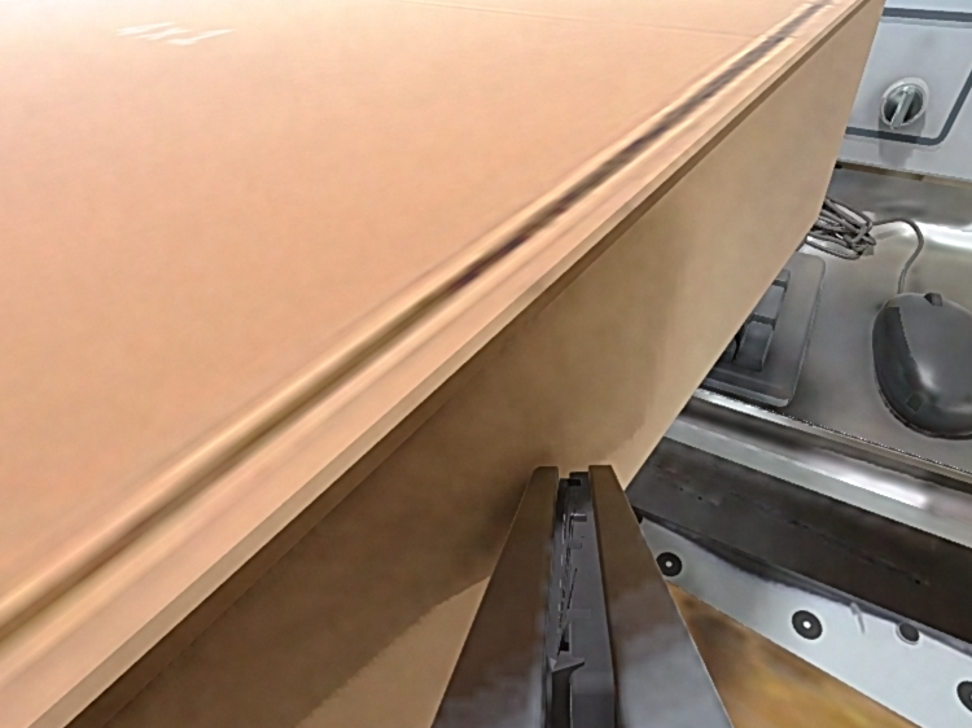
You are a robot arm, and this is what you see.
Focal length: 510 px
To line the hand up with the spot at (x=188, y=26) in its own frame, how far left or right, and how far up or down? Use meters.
0.114 m to the left and 0.118 m up.
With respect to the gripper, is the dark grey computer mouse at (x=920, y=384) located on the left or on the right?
Right.
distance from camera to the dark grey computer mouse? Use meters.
0.290 m.
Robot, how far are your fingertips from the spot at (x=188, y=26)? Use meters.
0.185 m.
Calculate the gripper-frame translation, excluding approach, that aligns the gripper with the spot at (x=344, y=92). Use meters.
0.043 m to the left and 0.074 m up.
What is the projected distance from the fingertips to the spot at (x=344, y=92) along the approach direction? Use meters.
0.023 m.
